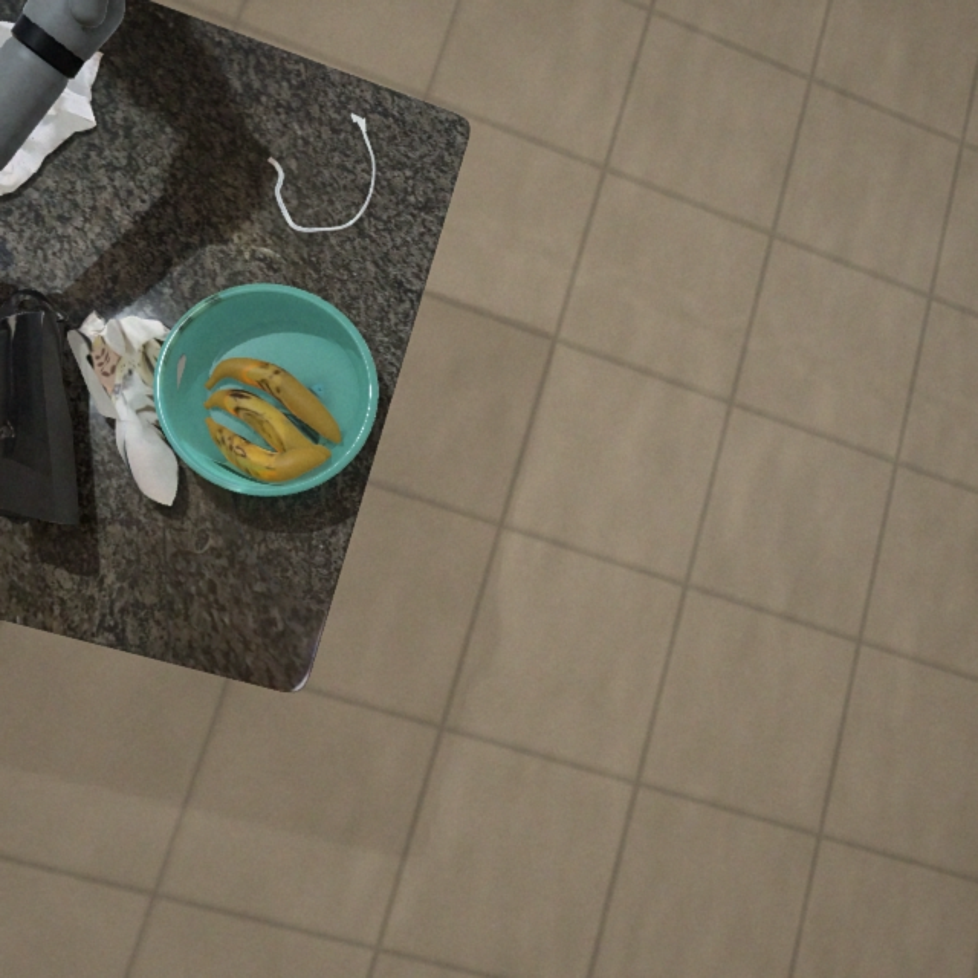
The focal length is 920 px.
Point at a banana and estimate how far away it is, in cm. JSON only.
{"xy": [304, 410], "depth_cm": 115.8}
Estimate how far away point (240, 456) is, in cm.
113.1
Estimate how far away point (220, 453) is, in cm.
114.6
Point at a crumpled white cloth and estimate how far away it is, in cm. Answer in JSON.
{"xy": [113, 362], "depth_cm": 111.4}
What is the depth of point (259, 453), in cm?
113.4
